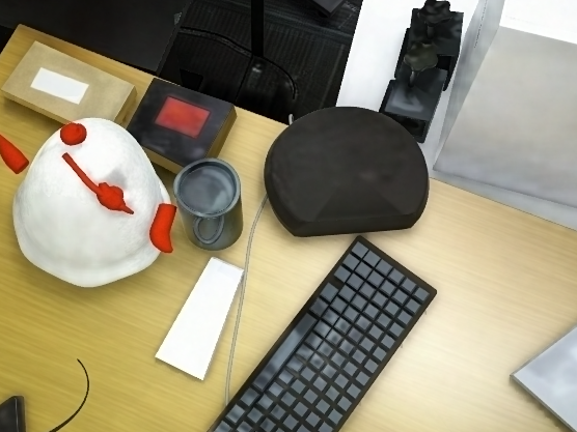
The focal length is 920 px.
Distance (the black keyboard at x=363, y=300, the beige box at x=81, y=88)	18.6 inches.
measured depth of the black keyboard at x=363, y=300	45.6 inches.
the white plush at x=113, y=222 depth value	41.4 inches.
